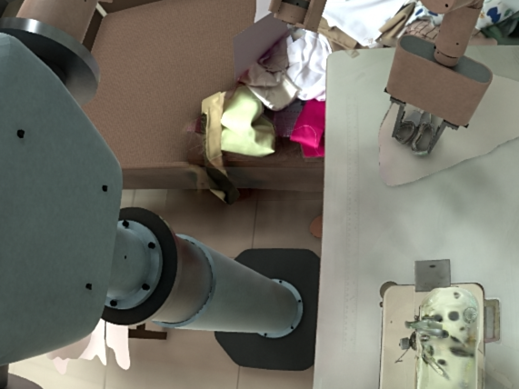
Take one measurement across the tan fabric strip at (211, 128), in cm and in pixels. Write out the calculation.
Real size ≈ 21.2 cm
Edges: (210, 96), (212, 159)
Size in the image = √((212 - 210)² + (159 - 96)²) = 63 px
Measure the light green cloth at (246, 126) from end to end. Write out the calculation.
Real size ≈ 22.4 cm
Edges: (245, 84), (248, 156)
Size in the image = √((248 - 245)² + (156 - 84)²) = 72 px
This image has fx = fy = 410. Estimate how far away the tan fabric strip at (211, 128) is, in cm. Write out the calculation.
Depth = focal length · real size / size in the image = 410 · 21.2 / 63 = 138.0 cm
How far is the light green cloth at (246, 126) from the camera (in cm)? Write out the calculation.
Depth = focal length · real size / size in the image = 410 · 22.4 / 72 = 127.6 cm
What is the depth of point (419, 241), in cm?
69.4
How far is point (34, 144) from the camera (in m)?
0.31
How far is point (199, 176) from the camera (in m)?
1.51
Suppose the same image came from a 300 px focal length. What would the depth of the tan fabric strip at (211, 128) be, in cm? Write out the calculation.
Depth = focal length · real size / size in the image = 300 · 21.2 / 63 = 101.0 cm
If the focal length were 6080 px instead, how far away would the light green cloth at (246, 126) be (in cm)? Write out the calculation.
Depth = focal length · real size / size in the image = 6080 · 22.4 / 72 = 1891.6 cm
